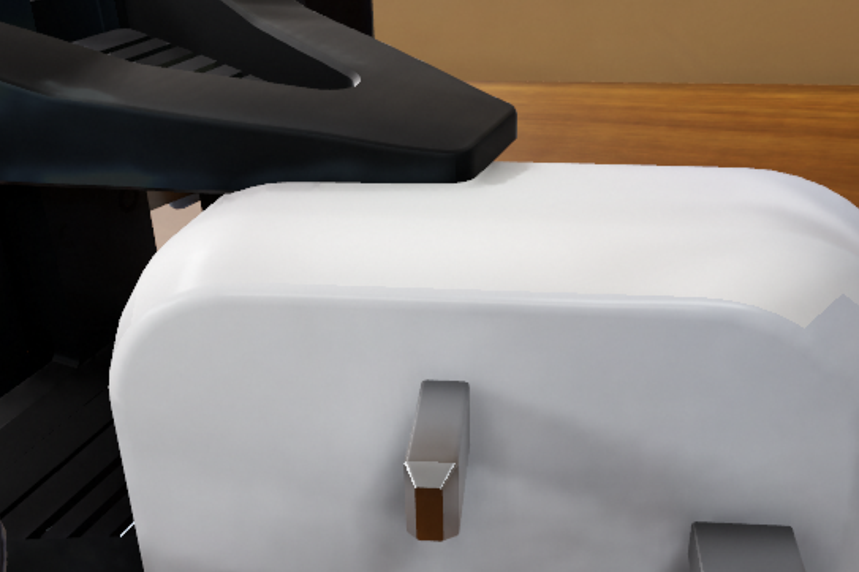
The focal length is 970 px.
Calculate the tool-frame translation, excluding approach, that aligns the gripper with the point at 209,146. Report lengths in centimeters. left by 2.6, then up by 3.3
What's the forward offset of the point at 209,146 from the fingertips along the tool axis? Report lengths in centimeters. 1.3
